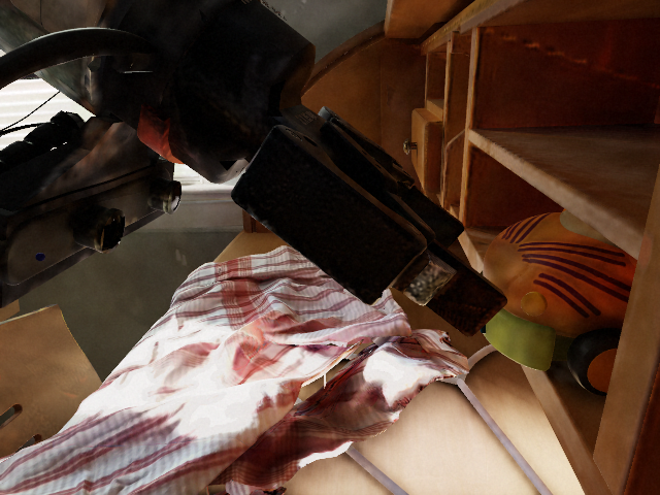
(1) From the viewpoint of this shot, is the point at (x=129, y=172) under 4 inches away? True or false?
Solution: False.
(2) From the camera, how far is the desk drawer near (x=429, y=146)?
Solution: Around 20.1 inches.
(3) In terms of depth, which comes first from the camera: the white clothes hanger near (x=531, y=473) or the point at (x=588, y=289)?
Solution: The point at (x=588, y=289).
(4) How far back from the point at (x=0, y=244) is the point at (x=275, y=391) along the optical axis?
Solution: Around 8.3 inches.
(5) whether the point at (x=282, y=347) is farther from the viewer than the point at (x=72, y=4)
True or false?
Solution: True.
(6) What distance separates the point at (x=125, y=55) from the camera?
Solution: Around 5.5 inches.
